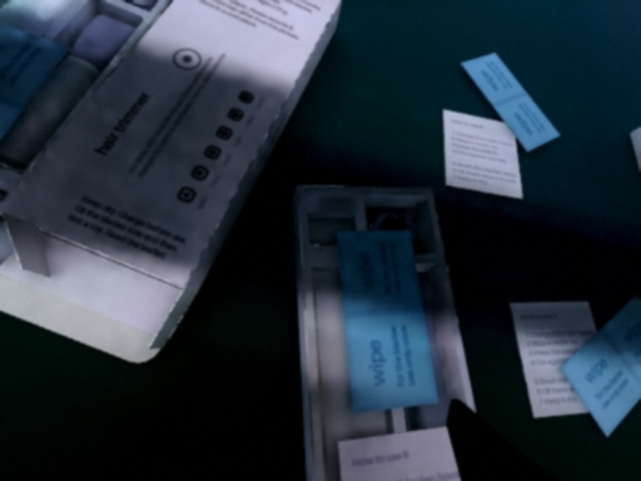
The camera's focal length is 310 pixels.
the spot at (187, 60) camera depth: 8.3 in
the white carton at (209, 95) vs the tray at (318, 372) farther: the white carton
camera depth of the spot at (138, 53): 8.1 in
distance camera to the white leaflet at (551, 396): 8.5 in
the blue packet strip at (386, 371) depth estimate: 7.0 in
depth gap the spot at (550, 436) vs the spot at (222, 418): 1.2 in
